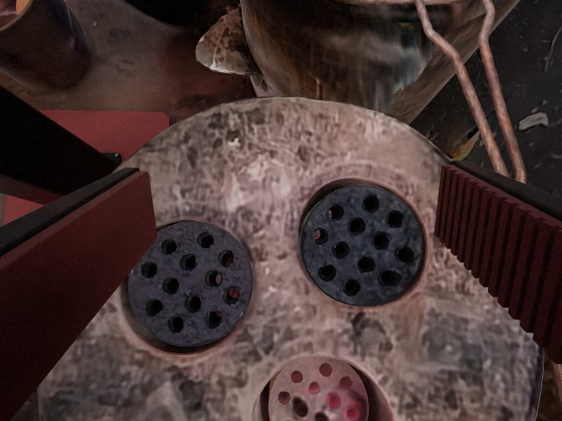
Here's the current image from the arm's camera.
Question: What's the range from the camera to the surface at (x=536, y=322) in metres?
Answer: 0.070

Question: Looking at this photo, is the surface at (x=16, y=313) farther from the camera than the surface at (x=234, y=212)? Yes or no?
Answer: no

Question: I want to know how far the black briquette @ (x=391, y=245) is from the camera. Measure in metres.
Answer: 0.319

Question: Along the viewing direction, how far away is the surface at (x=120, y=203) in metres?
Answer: 0.092

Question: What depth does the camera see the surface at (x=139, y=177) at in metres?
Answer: 0.105

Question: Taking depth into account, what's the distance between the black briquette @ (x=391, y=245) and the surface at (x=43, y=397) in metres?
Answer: 0.286

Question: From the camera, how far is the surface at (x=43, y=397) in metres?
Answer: 0.278

